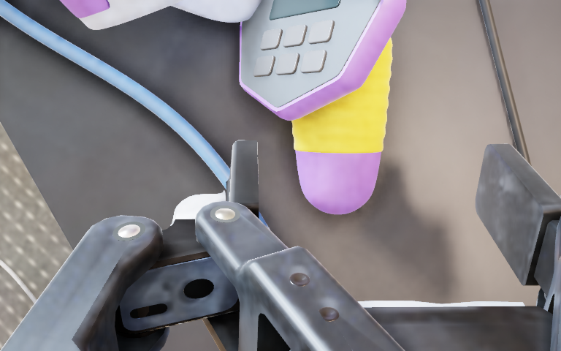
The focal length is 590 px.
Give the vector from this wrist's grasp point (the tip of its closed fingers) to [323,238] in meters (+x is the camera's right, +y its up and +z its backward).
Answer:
(-0.009, -0.026, -0.048)

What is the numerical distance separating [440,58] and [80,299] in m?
0.17

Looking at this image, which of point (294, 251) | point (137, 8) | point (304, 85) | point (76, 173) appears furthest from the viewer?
point (76, 173)

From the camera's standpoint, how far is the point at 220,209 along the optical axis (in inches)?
4.78

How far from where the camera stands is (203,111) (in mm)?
223

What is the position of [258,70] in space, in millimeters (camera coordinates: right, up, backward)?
(-8, 35, -201)

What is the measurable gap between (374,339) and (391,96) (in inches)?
6.07

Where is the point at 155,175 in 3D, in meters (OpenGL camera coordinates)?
(-0.046, 0.000, -0.221)

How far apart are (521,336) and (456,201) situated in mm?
133

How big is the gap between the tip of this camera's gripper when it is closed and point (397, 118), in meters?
0.06

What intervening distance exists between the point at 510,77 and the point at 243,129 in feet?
0.34

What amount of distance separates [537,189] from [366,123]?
0.215 feet

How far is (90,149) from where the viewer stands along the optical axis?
22.1 centimetres

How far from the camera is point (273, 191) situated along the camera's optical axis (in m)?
0.22

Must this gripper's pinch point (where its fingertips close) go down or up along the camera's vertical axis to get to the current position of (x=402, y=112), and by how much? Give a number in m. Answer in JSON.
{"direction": "up", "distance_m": 0.021}

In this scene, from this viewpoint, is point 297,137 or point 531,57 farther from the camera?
point 531,57

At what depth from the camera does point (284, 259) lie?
9.9 centimetres

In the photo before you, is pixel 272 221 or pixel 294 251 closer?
pixel 294 251

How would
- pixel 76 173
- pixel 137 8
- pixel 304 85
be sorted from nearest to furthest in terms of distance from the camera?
pixel 137 8
pixel 304 85
pixel 76 173

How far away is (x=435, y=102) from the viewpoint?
0.740 ft

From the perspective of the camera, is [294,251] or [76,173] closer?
[294,251]

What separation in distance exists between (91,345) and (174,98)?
145mm

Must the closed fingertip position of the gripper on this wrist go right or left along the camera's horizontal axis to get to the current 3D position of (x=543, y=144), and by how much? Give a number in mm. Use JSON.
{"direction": "right", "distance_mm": 75}

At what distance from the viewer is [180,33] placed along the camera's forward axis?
225 millimetres

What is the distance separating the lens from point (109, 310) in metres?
0.10

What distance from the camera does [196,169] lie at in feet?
0.73

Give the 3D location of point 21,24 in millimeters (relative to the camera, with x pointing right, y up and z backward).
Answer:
(-95, 55, -218)
